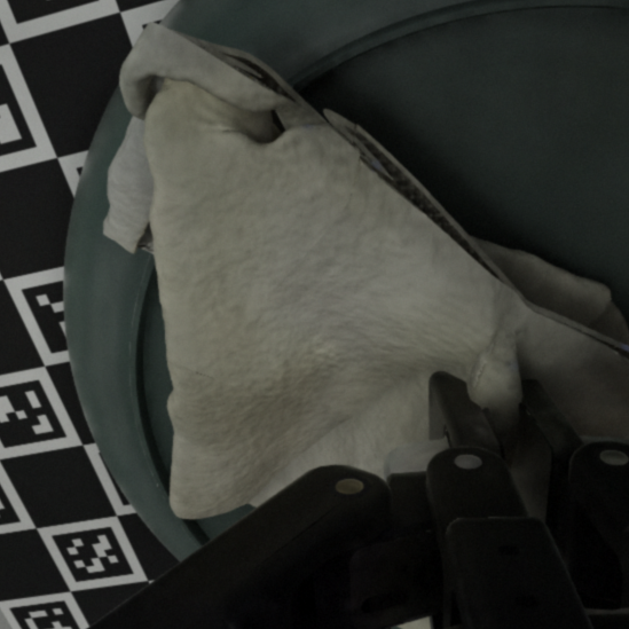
At what distance from the camera does pixel x=496, y=62 appear?
A) 35.1 centimeters
B) 16.9 centimeters
=> B
Estimate depth: pixel x=31, y=33.
A) 20.8 centimeters
B) 10.2 centimeters
C) 14.6 centimeters
=> A
Estimate how far pixel x=621, y=63 lies from pixel x=154, y=280 in the physical scene.
A) 5.8 centimeters
B) 21.4 centimeters
C) 3.0 centimeters
D) 11.1 centimeters
=> D
distance from camera to pixel x=136, y=308?
A) 5.3 centimeters
B) 39.0 centimeters
C) 10.3 centimeters
D) 20.0 centimeters
=> D
Can you see whether pixel x=621, y=63 or pixel x=154, y=280 is farther from the camera?
A) pixel x=154, y=280
B) pixel x=621, y=63
=> A
